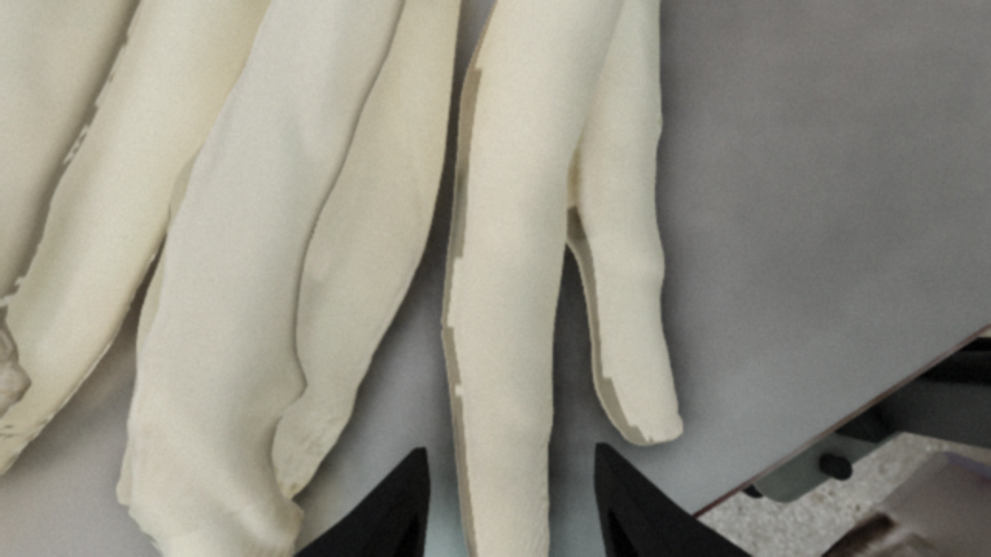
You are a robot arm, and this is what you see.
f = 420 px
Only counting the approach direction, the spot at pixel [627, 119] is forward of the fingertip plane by 5.6 centimetres.
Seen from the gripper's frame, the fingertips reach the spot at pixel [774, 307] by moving 8.9 centimetres to the right, 2.5 centimetres up and 4.5 centimetres forward.
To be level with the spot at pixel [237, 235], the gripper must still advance 1.7 centimetres.
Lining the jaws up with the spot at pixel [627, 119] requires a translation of 3.7 centimetres to the right and 8.4 centimetres up.
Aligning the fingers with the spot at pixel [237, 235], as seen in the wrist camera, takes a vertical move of 5.6 centimetres up.
